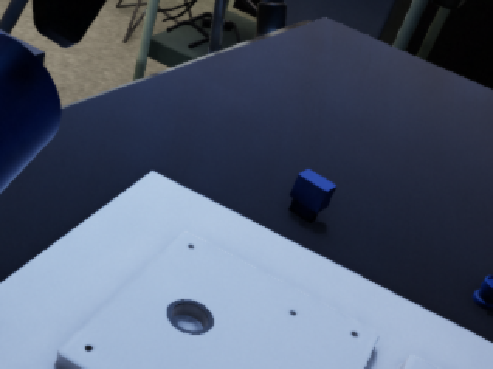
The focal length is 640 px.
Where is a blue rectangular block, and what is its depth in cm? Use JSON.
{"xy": [310, 186], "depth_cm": 38.3}
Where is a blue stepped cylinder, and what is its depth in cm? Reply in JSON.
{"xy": [487, 301], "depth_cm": 36.1}
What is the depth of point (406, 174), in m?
0.471
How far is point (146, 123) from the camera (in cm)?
45.2
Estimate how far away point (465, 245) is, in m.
0.412
